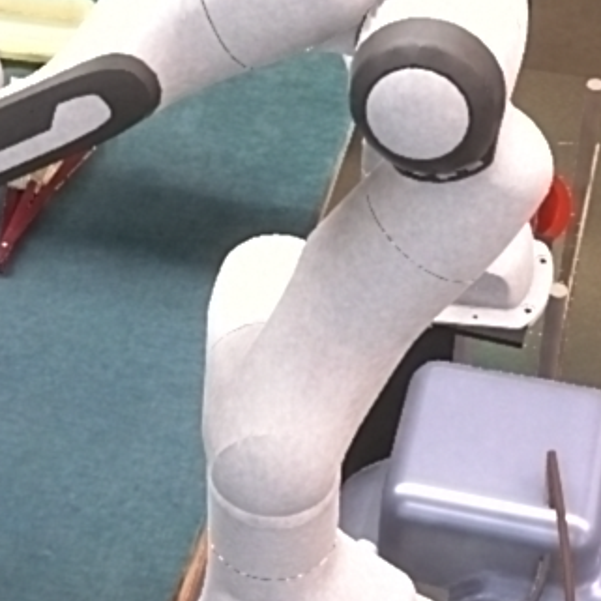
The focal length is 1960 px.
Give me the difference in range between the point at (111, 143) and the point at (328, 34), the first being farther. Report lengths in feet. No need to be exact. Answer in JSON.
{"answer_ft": 3}
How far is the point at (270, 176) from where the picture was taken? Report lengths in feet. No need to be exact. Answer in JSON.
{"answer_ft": 7}
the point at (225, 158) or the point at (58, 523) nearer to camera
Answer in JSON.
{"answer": "point at (58, 523)"}
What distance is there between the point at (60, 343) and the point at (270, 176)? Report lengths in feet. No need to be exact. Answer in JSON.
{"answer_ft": 1}
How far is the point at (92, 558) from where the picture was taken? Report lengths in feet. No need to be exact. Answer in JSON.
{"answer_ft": 6}
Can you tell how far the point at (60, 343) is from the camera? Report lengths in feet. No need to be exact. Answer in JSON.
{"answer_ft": 7}
